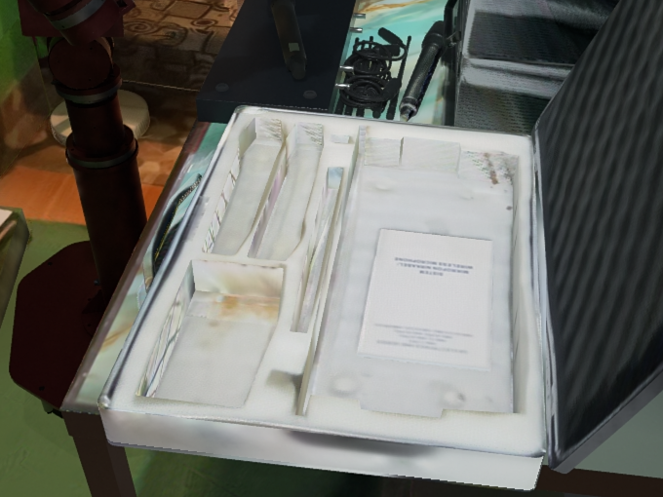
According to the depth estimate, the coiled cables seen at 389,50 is 5.1 feet from the camera.
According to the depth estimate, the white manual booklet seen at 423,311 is 3.4 feet from the camera.
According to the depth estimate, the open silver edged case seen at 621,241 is 2.8 feet from the camera.
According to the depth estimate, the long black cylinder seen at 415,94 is 4.7 feet from the camera.
